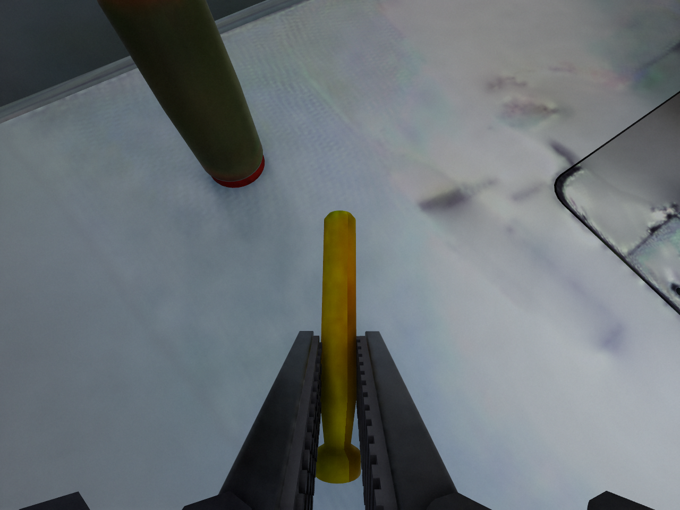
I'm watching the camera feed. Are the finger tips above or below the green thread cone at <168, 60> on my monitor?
below
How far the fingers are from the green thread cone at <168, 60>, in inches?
about 5.1 inches
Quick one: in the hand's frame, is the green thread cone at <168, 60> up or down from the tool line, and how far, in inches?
up by 4.2 inches
